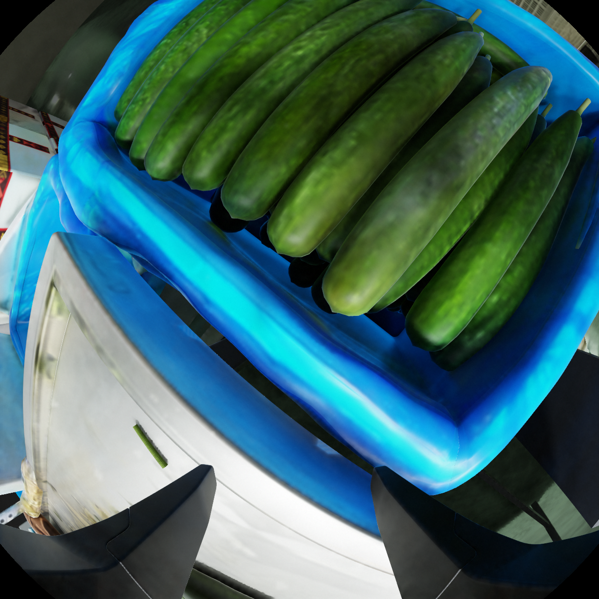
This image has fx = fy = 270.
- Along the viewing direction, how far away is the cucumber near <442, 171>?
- 4.2 inches
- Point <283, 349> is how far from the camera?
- 4.8 inches
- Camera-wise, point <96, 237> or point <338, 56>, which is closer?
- point <338, 56>
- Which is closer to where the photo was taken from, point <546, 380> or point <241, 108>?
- point <546, 380>
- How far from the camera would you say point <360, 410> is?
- 4.6 inches
